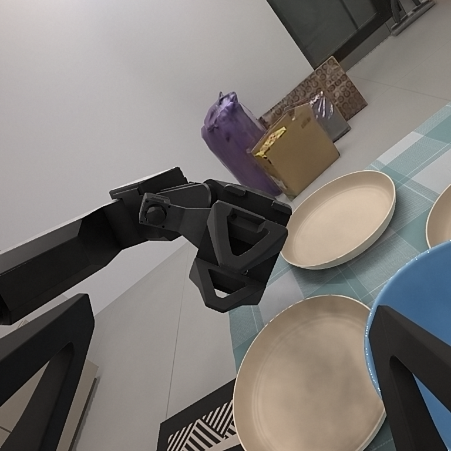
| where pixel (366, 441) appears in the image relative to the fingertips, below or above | below |
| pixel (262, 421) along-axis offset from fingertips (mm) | 146 |
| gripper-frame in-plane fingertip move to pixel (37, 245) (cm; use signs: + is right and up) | [-26, -18] |
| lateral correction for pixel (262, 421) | right |
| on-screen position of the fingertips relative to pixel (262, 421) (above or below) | above |
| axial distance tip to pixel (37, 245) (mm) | 293 |
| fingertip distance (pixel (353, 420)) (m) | 0.29 |
